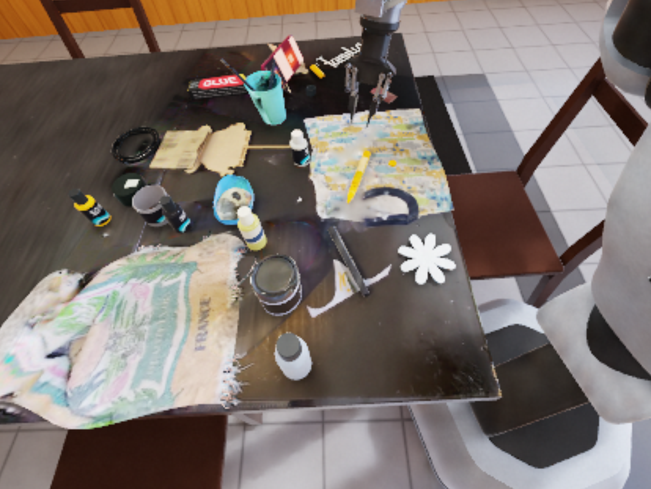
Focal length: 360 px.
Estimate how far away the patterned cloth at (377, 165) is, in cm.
75.9
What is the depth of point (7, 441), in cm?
121.1
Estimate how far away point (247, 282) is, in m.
0.626
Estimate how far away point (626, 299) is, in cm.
39.8
